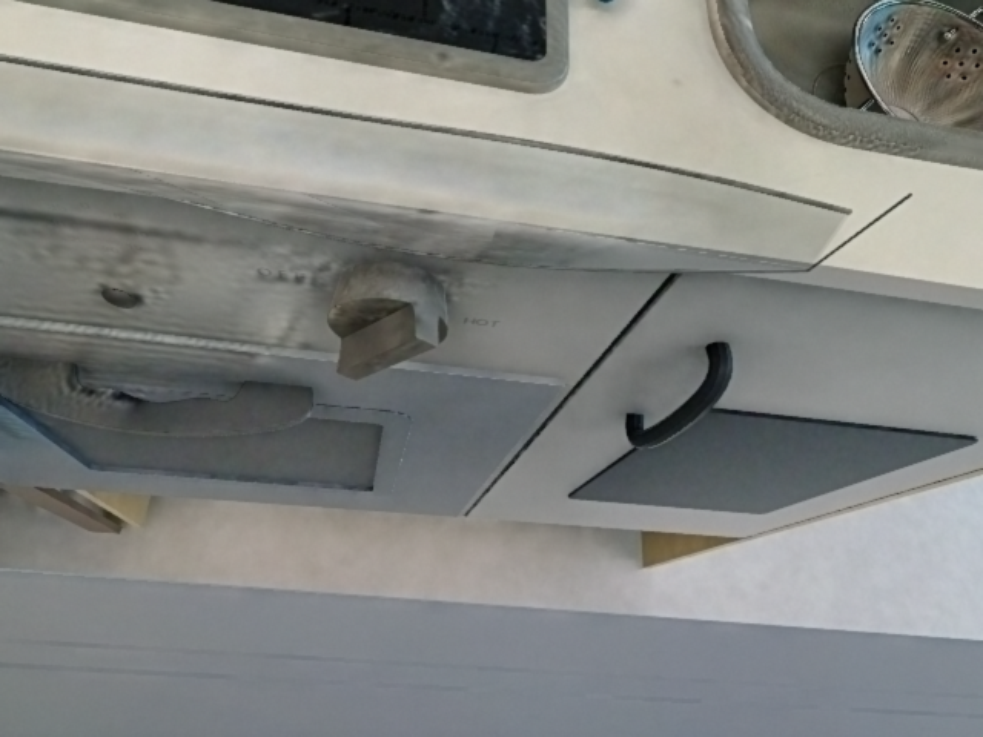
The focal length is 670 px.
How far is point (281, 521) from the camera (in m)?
0.782
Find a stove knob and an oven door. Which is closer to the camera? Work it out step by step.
Stove knob: pixel (409, 297), depth ≈ 20.5 cm
Oven door: pixel (389, 433), depth ≈ 35.9 cm
Depths: 20.5 < 35.9
Closer to the camera: stove knob
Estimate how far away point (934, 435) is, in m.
0.336
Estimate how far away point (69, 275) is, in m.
0.225
